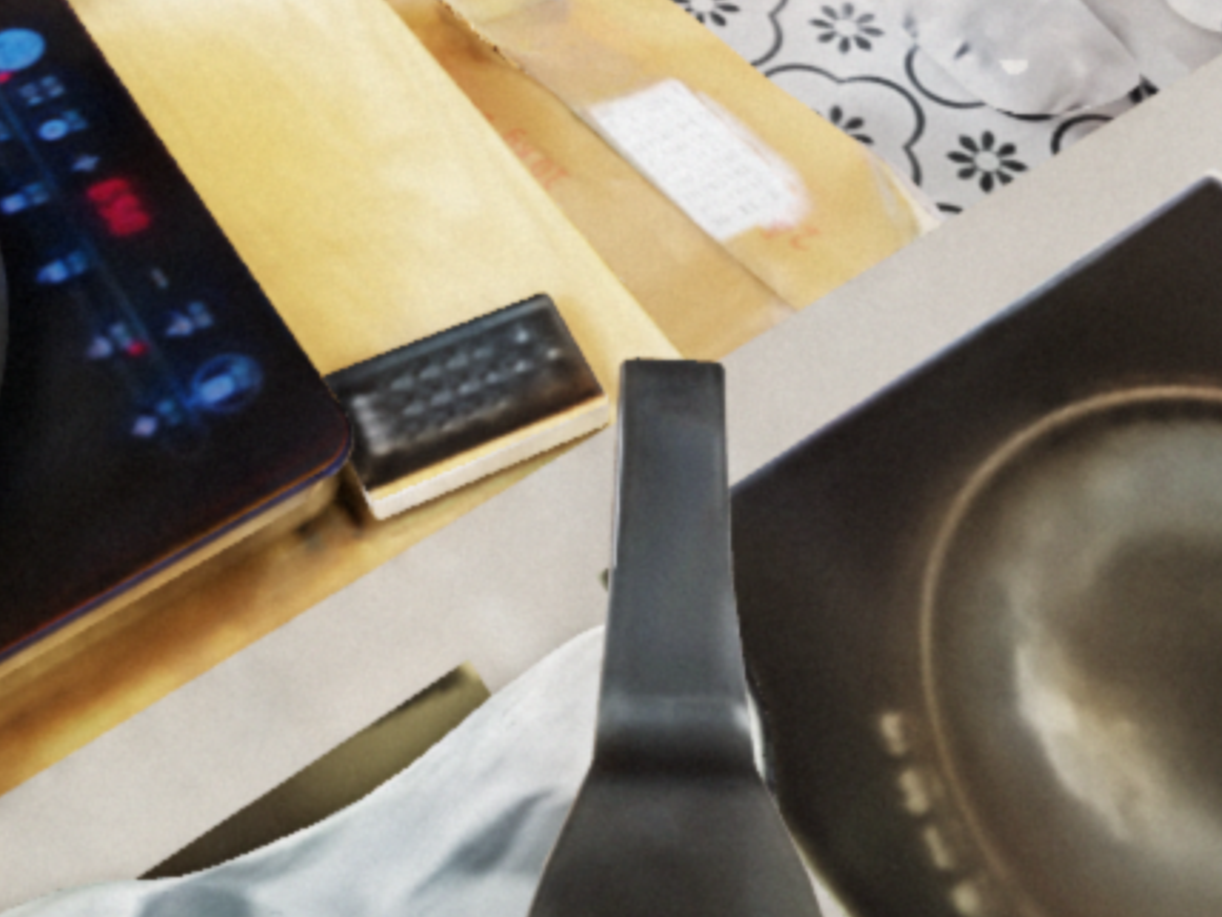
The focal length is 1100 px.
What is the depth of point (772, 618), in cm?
34.4
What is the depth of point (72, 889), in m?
0.29
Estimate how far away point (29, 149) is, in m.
0.43
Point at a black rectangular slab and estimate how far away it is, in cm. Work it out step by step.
Position in the image: (546, 387)
Edge pixels: (437, 331), (496, 471)
Size in the image = sqrt((496 - 437)^2 + (471 - 331)^2) = 152 px
Real size ≈ 6.0 cm
Distance = focal length * real size / size in the image = 1100 * 6.0 / 152 = 43.4 cm
